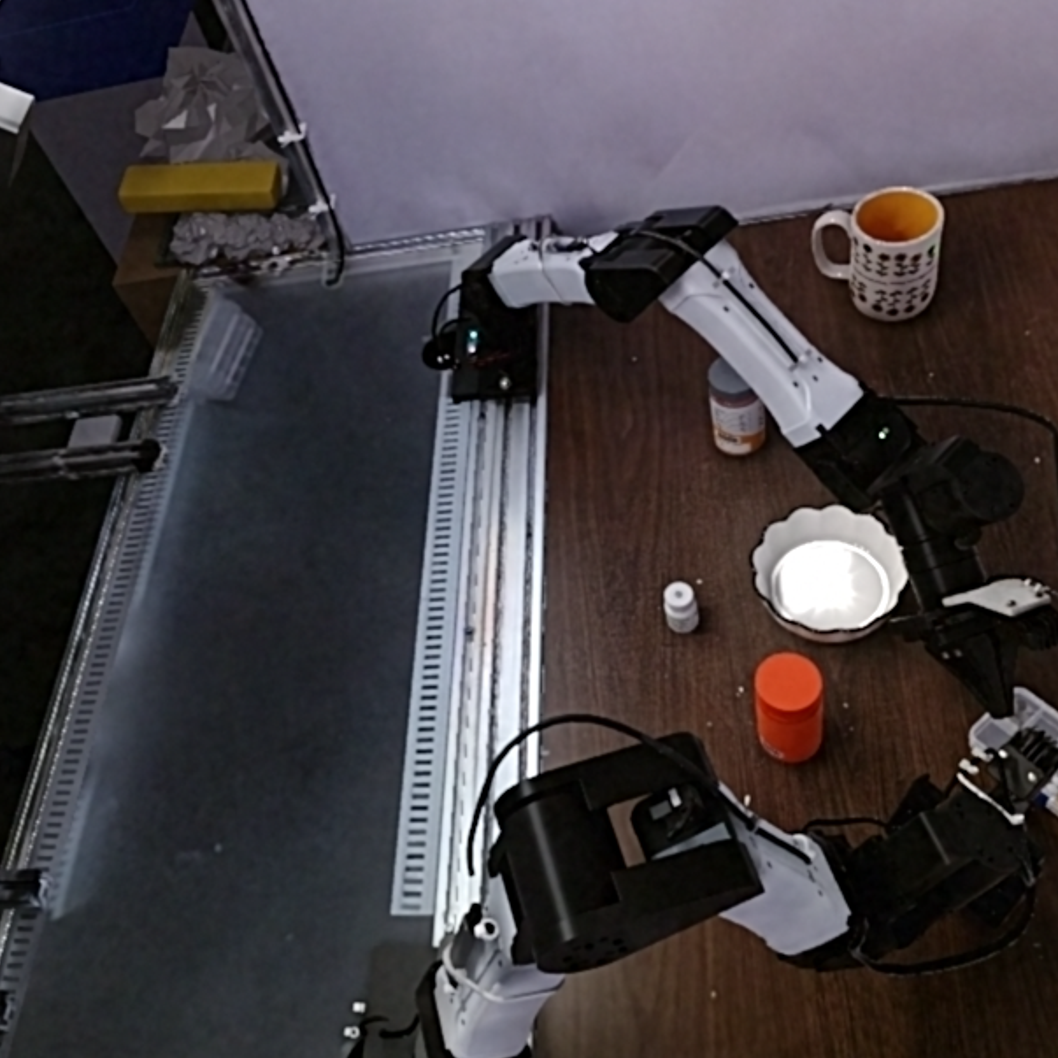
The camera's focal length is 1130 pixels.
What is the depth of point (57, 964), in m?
1.05
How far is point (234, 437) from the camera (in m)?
1.41
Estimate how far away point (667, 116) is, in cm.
137.8
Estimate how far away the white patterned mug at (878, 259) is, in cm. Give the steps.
Real size: about 13.8 cm
Opposite edges: (878, 191), (878, 319)
Apparent size = 319 - 191 = 128 px
Depth = focal length * real size / apparent size = 1130 * 13.8 / 128 = 121.8 cm
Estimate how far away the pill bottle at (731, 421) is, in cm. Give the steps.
Real size: about 5.2 cm
Opposite edges: (712, 421), (764, 421)
Apparent size = 764 - 712 = 52 px
Depth = focal length * real size / apparent size = 1130 * 5.2 / 52 = 113.0 cm
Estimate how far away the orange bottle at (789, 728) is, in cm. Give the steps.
Real size: about 5.0 cm
Opposite edges: (759, 730), (820, 728)
Apparent size = sqrt((820 - 759)^2 + (730 - 728)^2) = 61 px
Depth = focal length * real size / apparent size = 1130 * 5.0 / 61 = 92.6 cm
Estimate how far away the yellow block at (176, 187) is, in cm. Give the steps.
Real size: about 23.3 cm
Opposite edges: (119, 189), (280, 184)
Apparent size = sqrt((280 - 119)^2 + (189 - 184)^2) = 161 px
Depth = focal length * real size / apparent size = 1130 * 23.3 / 161 = 163.5 cm
